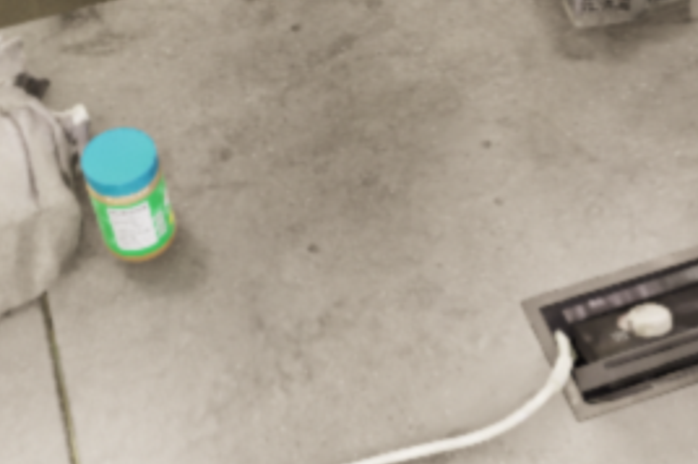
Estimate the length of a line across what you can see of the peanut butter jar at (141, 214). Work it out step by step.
Actual size ≈ 7.3 cm
Opposite edges: (99, 226), (171, 206)
Size in the image = sqrt((171 - 99)^2 + (226 - 206)^2) = 75 px
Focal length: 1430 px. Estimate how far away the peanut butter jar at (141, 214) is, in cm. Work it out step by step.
Depth = focal length * actual size / size in the image = 1430 * 7.3 / 75 = 139.2 cm
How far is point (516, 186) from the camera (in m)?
1.482
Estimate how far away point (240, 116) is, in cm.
157.5
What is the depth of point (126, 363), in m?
1.362
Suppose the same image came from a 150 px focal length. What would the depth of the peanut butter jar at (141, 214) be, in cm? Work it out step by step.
Depth = focal length * actual size / size in the image = 150 * 7.3 / 75 = 14.6 cm
